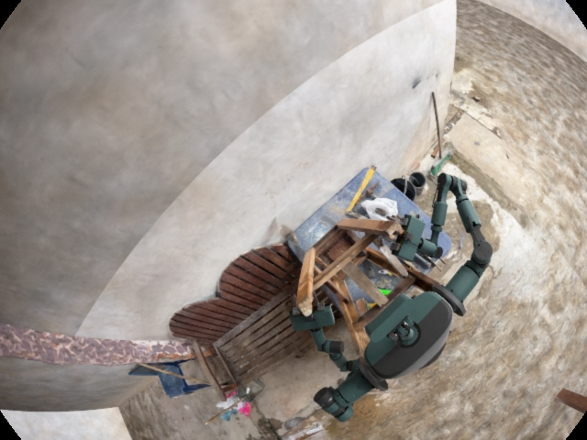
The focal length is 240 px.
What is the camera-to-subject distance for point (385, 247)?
93.6 centimetres

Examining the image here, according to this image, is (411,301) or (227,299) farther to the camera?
(227,299)

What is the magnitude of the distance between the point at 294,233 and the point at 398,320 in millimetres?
1076

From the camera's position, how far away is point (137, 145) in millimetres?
632

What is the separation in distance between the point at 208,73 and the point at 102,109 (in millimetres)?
341

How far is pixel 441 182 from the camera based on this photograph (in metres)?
0.830

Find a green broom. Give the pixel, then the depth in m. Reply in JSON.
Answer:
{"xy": [448, 154], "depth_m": 1.935}

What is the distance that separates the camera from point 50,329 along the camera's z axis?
77.9 centimetres

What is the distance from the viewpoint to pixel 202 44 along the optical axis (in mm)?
534

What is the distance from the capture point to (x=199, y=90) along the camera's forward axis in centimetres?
63.9

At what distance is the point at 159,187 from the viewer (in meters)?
0.791

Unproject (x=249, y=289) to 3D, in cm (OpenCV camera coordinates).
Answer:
(-30.7, 48.7, 163.2)

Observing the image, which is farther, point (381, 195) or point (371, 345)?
point (381, 195)

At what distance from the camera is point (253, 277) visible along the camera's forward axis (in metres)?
1.573

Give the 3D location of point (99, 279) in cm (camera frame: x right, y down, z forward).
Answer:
(-91.4, 27.9, 85.5)

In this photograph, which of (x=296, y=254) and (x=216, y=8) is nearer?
(x=216, y=8)

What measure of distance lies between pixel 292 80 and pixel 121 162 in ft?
2.203

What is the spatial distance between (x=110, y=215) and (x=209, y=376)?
4.939ft
